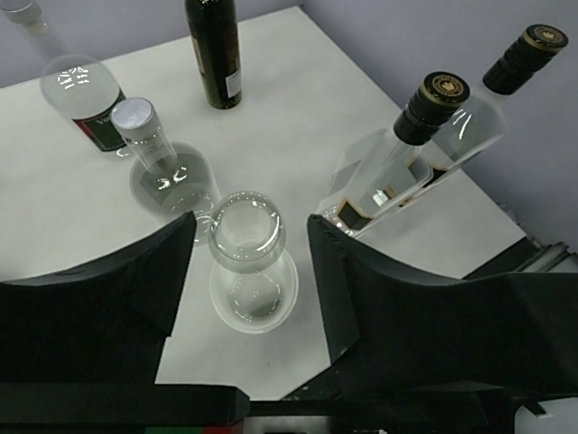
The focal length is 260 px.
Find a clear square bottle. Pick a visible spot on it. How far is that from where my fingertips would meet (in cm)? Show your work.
Where the fingertips would meet: pixel (251, 211), depth: about 14.3 cm
Clear square bottle: pixel (372, 192), depth: about 23.3 cm
Forward = object depth - fingertip depth = 23.3 - 14.3 = 9.0 cm
Right of the fingertips: about 10.3 cm
Down from the fingertips: about -0.5 cm
Total distance = sqrt(forward^2 + right^2 + down^2) = sqrt(9.0^2 + 10.3^2 + (-0.5)^2) = 13.7 cm
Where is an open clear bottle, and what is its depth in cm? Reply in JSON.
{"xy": [251, 271], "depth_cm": 10.2}
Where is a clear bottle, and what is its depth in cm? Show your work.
Position in the image: (70, 95)
Opposite edges: (54, 110), (102, 63)
Size in pixels = sqrt((102 - 54)^2 + (110 - 63)^2) = 67 px
True size: about 8.9 cm
Depth = focal length * true size / size in pixels = 260 * 8.9 / 67 = 34.5 cm
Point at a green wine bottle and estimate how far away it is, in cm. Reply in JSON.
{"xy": [204, 11], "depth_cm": 35.7}
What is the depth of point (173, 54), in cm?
60.5
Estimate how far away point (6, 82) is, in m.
0.550
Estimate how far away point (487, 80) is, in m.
0.231
